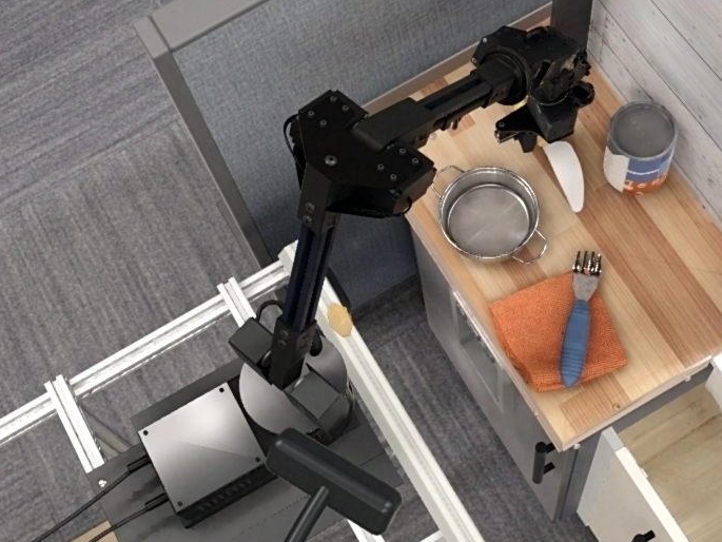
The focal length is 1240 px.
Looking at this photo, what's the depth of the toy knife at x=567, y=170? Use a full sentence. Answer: The depth of the toy knife at x=567, y=170 is 120.8 centimetres.
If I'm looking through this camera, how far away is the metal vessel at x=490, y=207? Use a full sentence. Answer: The metal vessel at x=490, y=207 lies at roughly 123.4 centimetres from the camera.
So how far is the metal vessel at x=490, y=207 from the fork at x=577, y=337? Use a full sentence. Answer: A string stretched from the metal vessel at x=490, y=207 to the fork at x=577, y=337 would measure 16.4 centimetres.
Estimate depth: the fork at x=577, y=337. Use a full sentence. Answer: The fork at x=577, y=337 lies at roughly 115.7 centimetres from the camera.
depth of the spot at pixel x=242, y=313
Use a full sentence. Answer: The spot at pixel x=242, y=313 is at a depth of 123.4 centimetres.
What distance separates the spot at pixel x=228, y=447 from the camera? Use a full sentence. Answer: From where the picture was taken, the spot at pixel x=228, y=447 is about 112.7 centimetres away.
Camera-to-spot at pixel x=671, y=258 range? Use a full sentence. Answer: Along the camera's viewing axis, the spot at pixel x=671, y=258 is 119.7 centimetres out.
